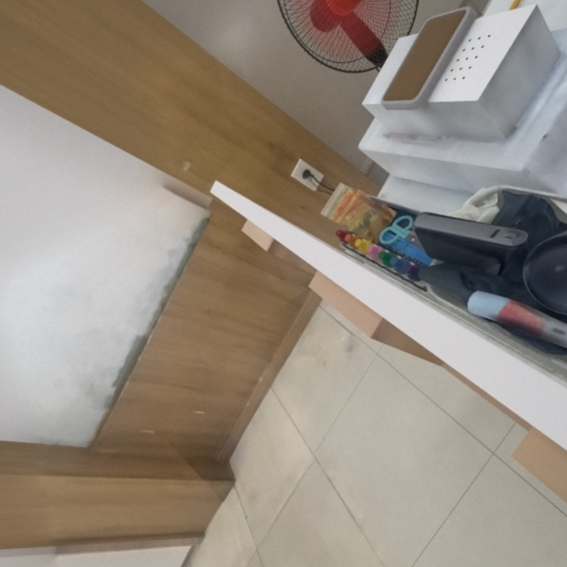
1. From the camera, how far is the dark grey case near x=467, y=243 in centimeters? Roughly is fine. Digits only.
30
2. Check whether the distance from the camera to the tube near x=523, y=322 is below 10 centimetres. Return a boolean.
false
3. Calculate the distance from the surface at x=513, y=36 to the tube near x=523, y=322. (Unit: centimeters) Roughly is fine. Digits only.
23
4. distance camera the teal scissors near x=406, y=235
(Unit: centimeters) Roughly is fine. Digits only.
46
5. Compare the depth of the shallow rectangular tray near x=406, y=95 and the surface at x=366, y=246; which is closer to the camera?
shallow rectangular tray near x=406, y=95
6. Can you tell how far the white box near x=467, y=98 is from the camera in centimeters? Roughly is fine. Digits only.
30
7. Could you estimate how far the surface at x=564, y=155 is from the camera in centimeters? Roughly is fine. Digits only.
31
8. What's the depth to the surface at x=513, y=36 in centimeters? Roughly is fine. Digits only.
29
